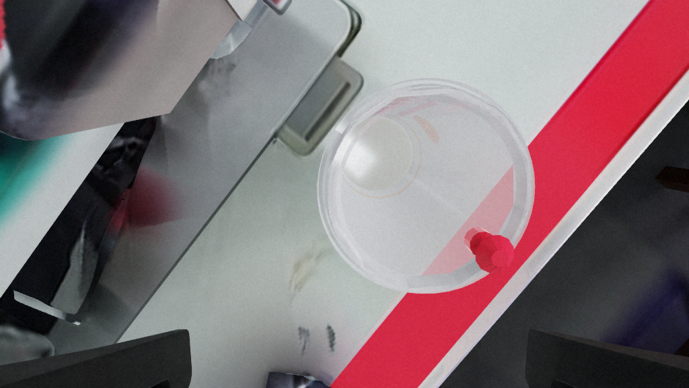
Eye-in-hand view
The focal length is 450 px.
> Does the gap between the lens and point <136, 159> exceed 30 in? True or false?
false
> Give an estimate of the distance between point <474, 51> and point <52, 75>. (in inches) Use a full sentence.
The 3D distance between point <474, 51> and point <52, 75> comes to 11.5 in.
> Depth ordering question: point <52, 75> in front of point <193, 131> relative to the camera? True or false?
true
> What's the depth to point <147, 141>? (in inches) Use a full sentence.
The camera is separated from point <147, 141> by 13.3 in.
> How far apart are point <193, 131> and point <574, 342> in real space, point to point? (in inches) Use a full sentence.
The actual distance between point <193, 131> and point <574, 342> is close to 12.0 in.
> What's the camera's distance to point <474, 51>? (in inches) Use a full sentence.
From the viewpoint of this photo, point <474, 51> is 13.4 in away.
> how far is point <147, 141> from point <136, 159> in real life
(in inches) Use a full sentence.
A string stretched from point <136, 159> to point <147, 141> would measure 0.6 in.
